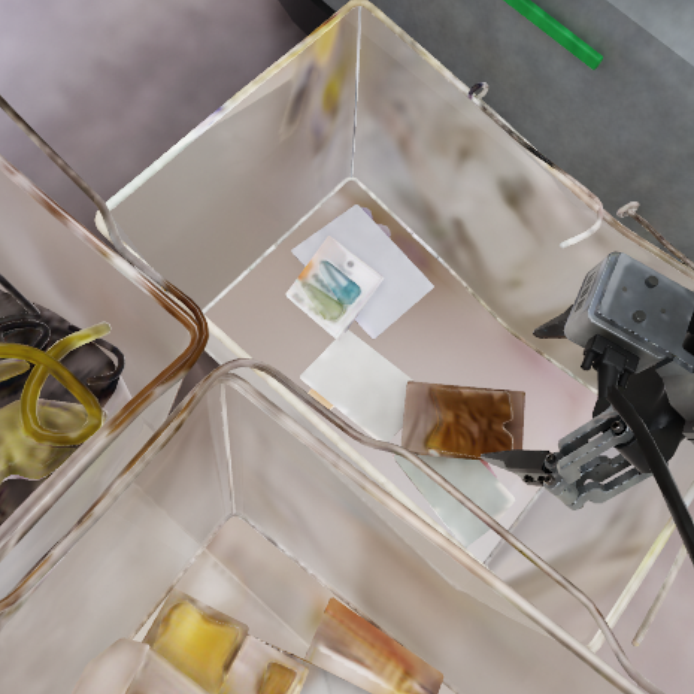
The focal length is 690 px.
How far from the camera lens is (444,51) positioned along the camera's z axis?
521mm

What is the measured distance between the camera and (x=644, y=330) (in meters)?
0.302

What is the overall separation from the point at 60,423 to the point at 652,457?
23.1 centimetres

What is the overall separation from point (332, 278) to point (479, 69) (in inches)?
7.73

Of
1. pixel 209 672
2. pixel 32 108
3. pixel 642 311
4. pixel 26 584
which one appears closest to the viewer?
pixel 26 584

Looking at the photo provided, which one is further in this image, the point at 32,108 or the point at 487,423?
the point at 32,108

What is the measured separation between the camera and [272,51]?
66.9cm

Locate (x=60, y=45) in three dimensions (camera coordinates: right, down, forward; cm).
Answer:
(-26.4, -27.8, 64.2)

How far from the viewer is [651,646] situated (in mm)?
529

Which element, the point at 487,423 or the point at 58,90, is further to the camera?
the point at 58,90

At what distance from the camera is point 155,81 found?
0.642 m

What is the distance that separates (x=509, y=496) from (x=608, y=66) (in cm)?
31.7

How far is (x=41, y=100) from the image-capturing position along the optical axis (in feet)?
2.038

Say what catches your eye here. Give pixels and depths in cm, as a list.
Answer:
- hair clip card (333, 293): 57.8 cm

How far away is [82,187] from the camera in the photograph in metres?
0.292

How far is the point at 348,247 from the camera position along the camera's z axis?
59.7cm

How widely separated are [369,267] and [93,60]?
0.324m

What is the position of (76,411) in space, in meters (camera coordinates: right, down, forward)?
(-0.114, 0.027, 0.292)
